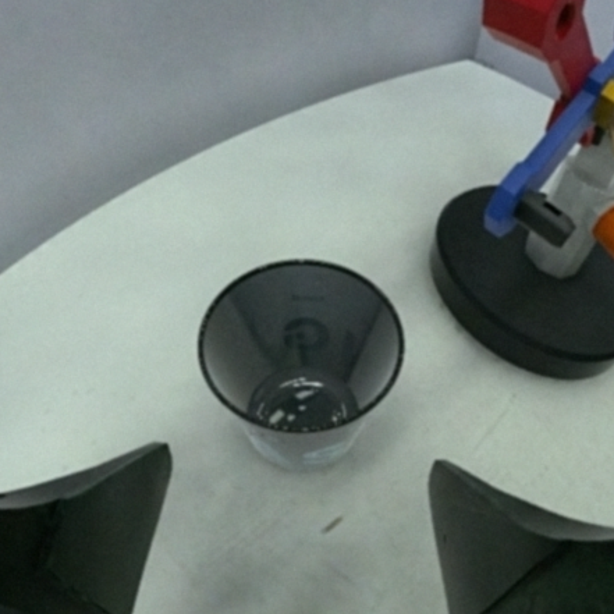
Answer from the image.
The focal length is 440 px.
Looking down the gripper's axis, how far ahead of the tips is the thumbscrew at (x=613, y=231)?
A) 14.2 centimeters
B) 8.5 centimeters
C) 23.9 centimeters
A
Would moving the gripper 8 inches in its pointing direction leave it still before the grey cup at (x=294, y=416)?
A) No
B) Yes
A
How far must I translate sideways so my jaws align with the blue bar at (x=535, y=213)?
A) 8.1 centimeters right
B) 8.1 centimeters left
A
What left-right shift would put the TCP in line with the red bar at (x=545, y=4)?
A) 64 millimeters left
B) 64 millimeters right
B
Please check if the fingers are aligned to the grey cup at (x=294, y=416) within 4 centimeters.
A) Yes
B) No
B
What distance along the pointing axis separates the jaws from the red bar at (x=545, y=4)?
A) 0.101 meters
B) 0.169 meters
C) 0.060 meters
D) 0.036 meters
D
